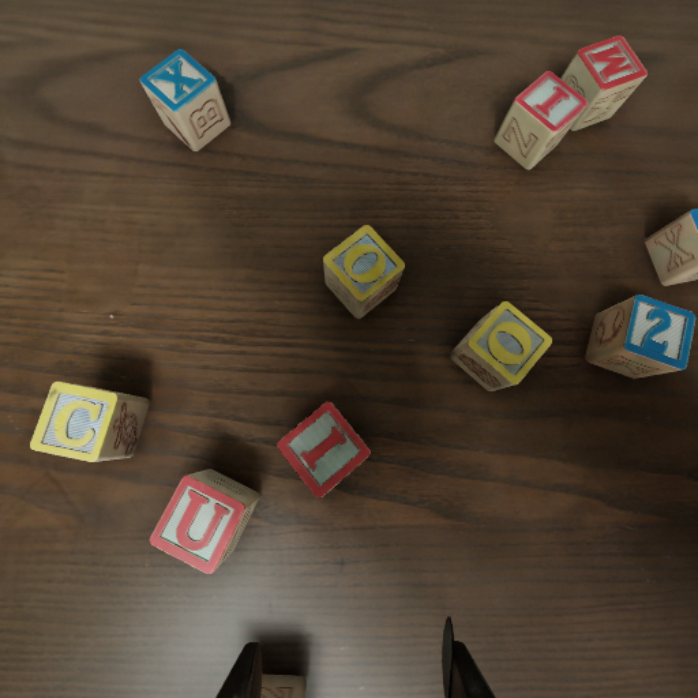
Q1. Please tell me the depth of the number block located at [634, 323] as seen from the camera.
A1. 18.1 cm

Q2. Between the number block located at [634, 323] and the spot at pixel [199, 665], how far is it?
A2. 25.5 cm

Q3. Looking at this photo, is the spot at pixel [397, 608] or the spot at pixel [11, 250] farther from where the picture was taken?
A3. the spot at pixel [11, 250]

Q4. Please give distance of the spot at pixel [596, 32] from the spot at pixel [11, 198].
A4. 38.2 cm

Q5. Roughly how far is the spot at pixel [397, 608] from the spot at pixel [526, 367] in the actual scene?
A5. 12.8 cm

